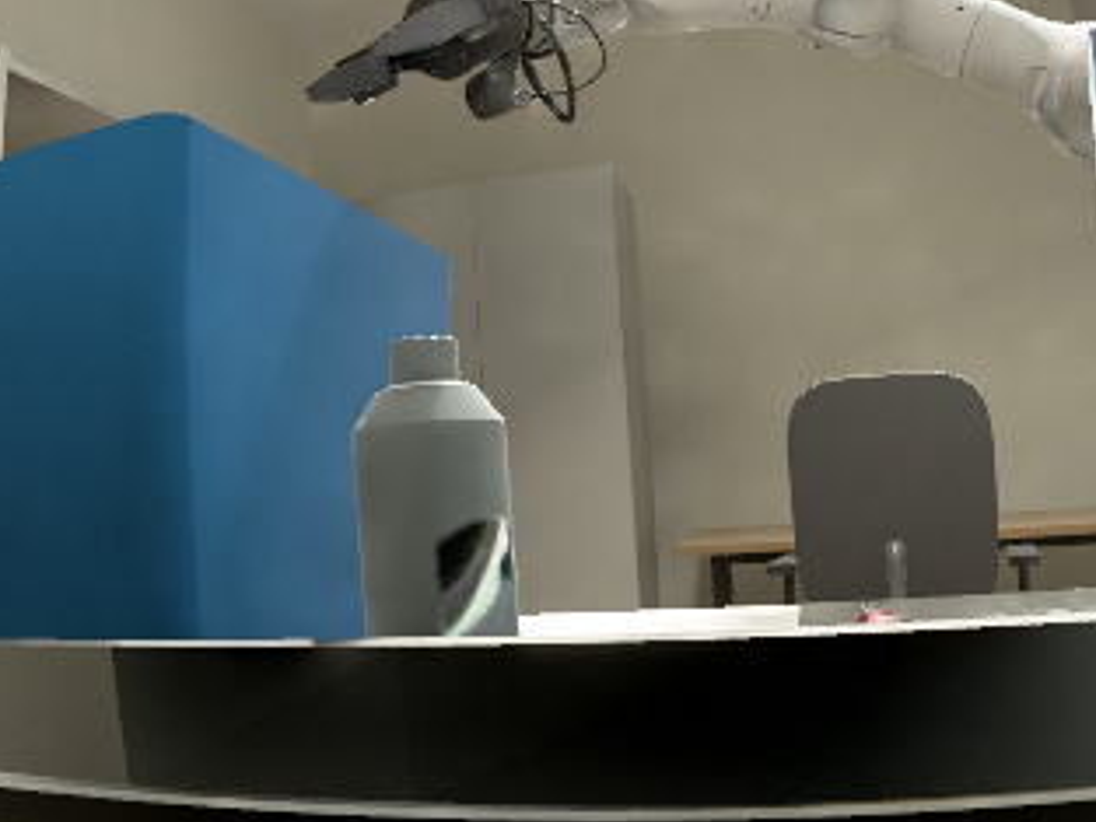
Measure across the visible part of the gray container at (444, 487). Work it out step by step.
Actual size: about 5.9 cm
Edges: (354, 494), (507, 483)
Apparent size = sqrt((507 - 354)^2 + (494 - 483)^2) = 153 px
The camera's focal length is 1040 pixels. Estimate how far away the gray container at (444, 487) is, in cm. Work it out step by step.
Distance = focal length * actual size / apparent size = 1040 * 5.9 / 153 = 40.1 cm
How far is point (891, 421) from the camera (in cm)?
216.8
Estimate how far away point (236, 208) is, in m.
0.421
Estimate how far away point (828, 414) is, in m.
2.212
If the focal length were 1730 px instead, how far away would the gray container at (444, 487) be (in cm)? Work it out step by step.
Distance = focal length * actual size / apparent size = 1730 * 5.9 / 153 = 66.7 cm
